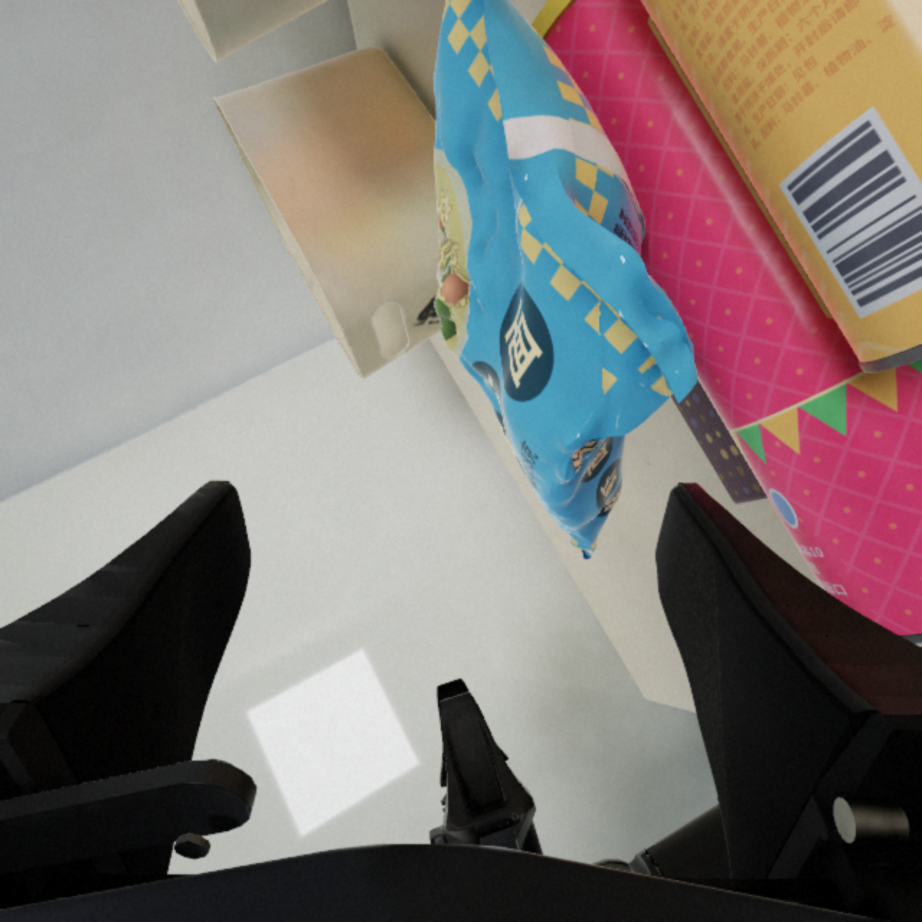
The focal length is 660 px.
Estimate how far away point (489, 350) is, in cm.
20.4
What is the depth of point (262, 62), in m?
0.593
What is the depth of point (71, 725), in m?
0.079
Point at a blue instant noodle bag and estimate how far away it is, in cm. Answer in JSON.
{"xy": [552, 309], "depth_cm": 16.5}
